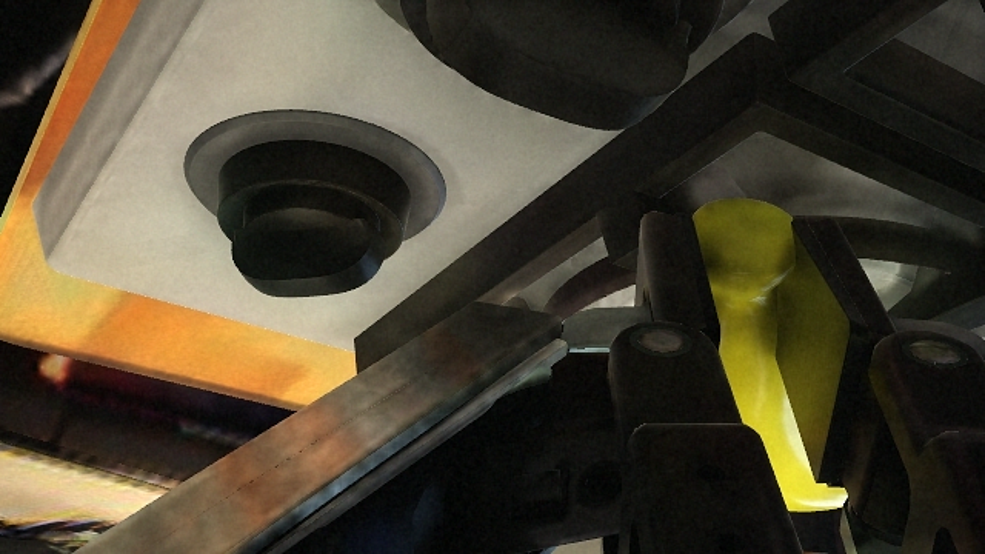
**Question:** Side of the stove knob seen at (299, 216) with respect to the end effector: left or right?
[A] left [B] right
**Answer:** A

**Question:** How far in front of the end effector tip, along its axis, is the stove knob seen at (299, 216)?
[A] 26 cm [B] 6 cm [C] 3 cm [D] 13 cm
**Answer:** C

